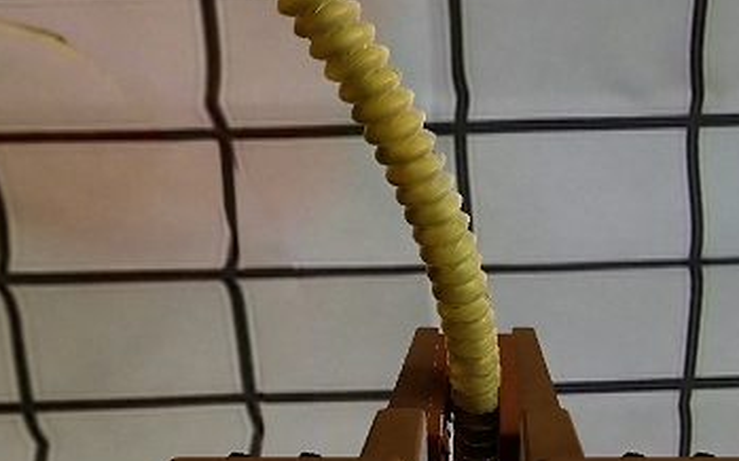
From the viewpoint of this photo, point [545, 392] is 116 mm away.
The straight-line distance between point [545, 392] and point [492, 341] is 13 mm.
Point [350, 75] appears at a camera distance of 97 mm.
Point [445, 282] sits 107 mm from the camera.
Point [350, 75] and point [445, 282] sit about 32 mm from each other.
The camera depth at point [492, 341] is 113 mm.
